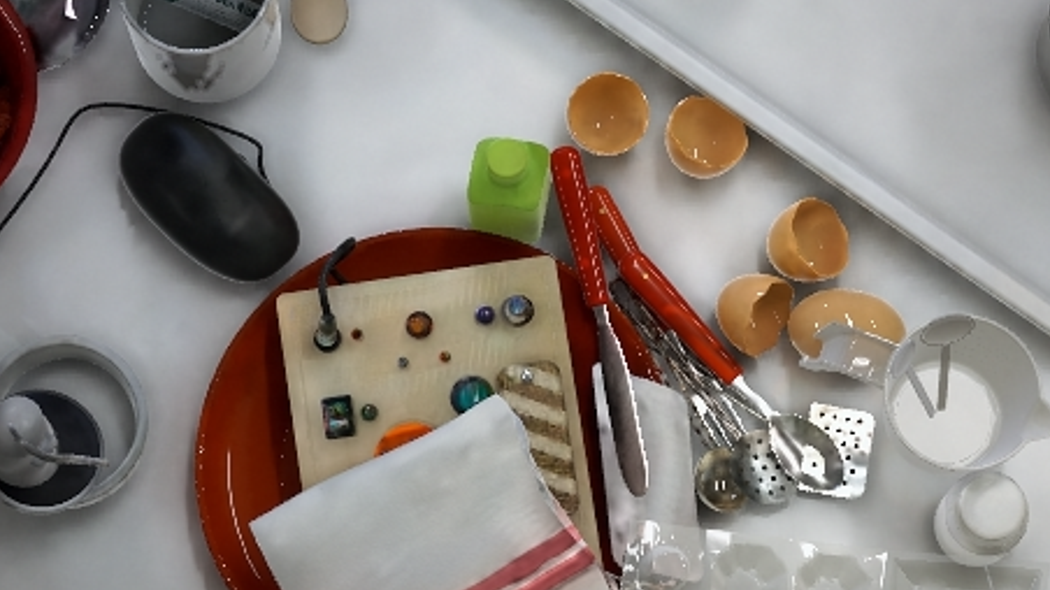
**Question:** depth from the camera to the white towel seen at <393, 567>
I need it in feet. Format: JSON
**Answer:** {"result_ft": 5.9}

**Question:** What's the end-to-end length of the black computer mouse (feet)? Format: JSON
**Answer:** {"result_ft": 0.4}

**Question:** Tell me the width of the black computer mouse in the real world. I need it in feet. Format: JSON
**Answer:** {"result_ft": 0.2}

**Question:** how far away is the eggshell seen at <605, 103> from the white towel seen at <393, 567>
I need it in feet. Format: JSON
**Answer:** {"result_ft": 1.0}

